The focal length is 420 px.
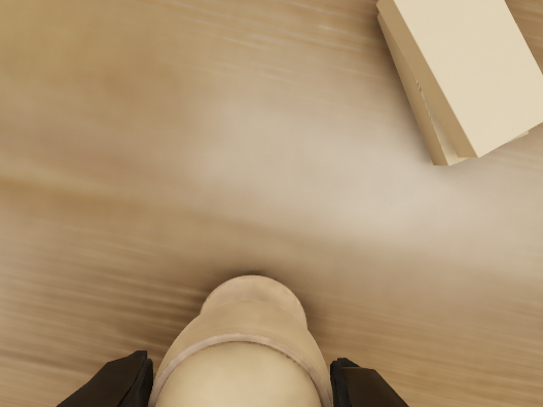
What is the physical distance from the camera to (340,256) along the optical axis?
0.164 metres

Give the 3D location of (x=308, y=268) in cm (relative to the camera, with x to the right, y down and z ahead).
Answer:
(1.4, 2.6, 16.5)

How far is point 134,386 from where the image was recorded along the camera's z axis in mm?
102

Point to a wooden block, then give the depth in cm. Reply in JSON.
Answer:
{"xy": [463, 36], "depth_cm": 12.7}

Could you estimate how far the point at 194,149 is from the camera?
0.526ft

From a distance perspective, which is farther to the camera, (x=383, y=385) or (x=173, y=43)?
(x=173, y=43)

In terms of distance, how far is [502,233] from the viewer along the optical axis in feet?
0.534

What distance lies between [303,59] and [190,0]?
0.048 meters

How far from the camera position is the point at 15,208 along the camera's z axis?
0.163 m

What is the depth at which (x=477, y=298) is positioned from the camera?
166 mm

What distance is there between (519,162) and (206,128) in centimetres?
12.1

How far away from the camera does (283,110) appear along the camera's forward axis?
15.9cm

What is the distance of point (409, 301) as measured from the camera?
16.6 centimetres

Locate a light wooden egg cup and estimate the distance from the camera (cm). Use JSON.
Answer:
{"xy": [249, 303], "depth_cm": 11.9}

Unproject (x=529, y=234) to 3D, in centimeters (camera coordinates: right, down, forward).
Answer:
(10.1, 1.2, 16.3)

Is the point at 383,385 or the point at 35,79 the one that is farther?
the point at 35,79

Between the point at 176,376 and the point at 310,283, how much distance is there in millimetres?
78

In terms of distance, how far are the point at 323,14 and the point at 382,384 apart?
0.127 m
